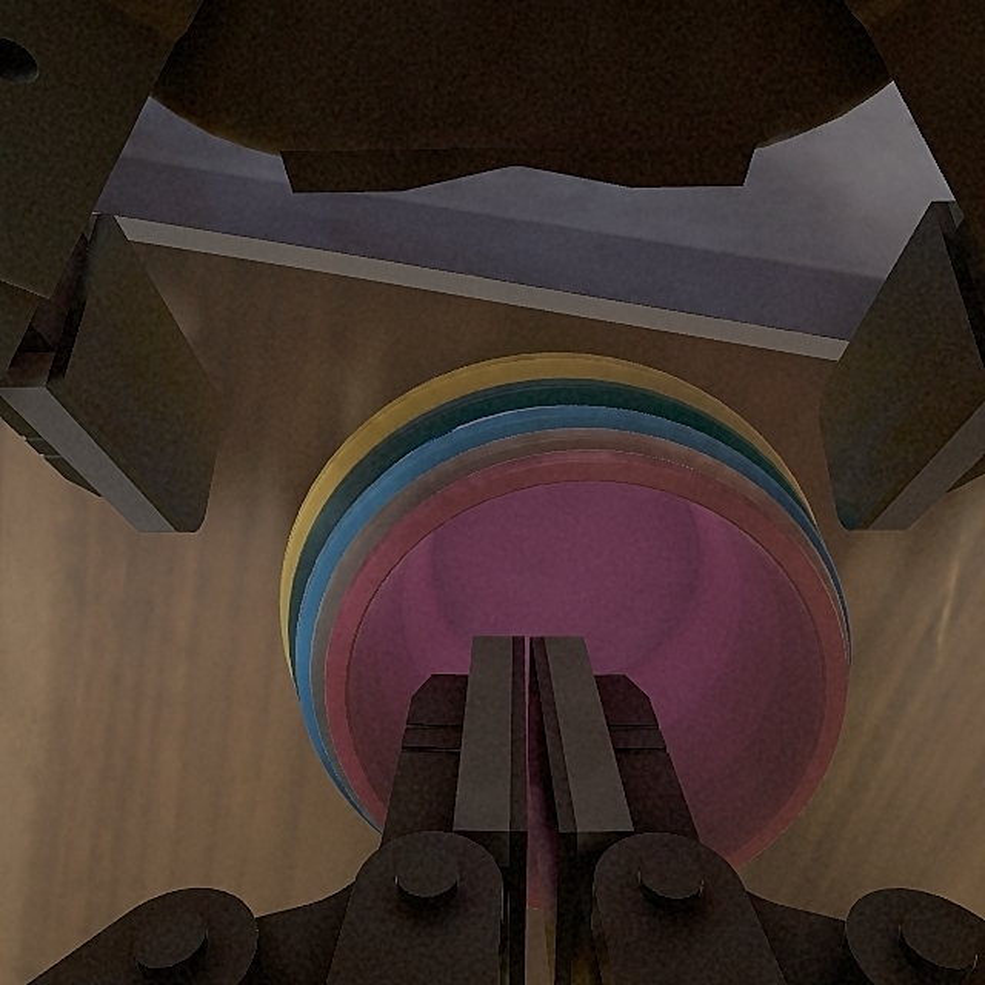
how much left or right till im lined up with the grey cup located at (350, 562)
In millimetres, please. 23 mm left
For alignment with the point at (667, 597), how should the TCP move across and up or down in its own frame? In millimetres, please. 30 mm right, 12 mm down
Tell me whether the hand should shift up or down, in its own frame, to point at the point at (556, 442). up
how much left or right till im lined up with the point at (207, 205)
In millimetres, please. 42 mm left
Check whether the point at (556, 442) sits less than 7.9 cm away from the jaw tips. yes
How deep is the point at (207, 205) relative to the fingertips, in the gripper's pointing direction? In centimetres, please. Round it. 3 cm
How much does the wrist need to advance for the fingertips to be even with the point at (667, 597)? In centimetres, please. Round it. 6 cm
